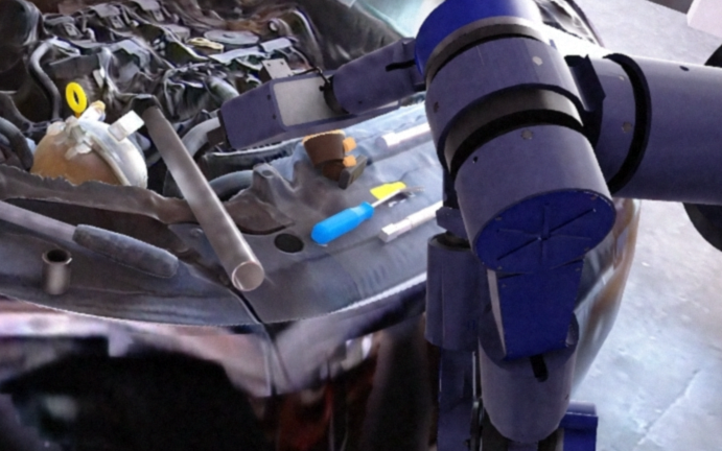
(1) Tell me the distance from the viewpoint to the metal socket near column 54, row 262. (Unit: cm) Round it. Format: JSON
Solution: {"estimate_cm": 86}
(2) Can you measure the metal socket near column 54, row 262 to the thin hose near column 41, row 74? (Unit: cm) Round it. Format: JSON
Solution: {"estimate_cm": 51}
(3) depth from camera for the spot at pixel column 594, row 234
(Unit: cm) Round it. Format: JSON
Solution: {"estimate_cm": 52}
(4) Checking: how far is the long silver pipe near column 213, row 227 from the dark grey hose near column 23, row 149? (Unit: cm) Round it. Format: JSON
Solution: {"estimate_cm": 32}
(5) What is the depth value of the long silver pipe near column 213, row 227? (Unit: cm) Round it. Format: JSON
Solution: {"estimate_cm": 96}
(6) What depth would a depth sensor at the camera report for the dark grey hose near column 23, row 149? (Unit: cm) Round it. Format: JSON
Solution: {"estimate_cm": 113}
(7) How far is the spot at pixel column 624, row 160 from the spot at pixel column 73, row 211? (Unit: cm) Round it. Format: JSON
Solution: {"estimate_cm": 63}
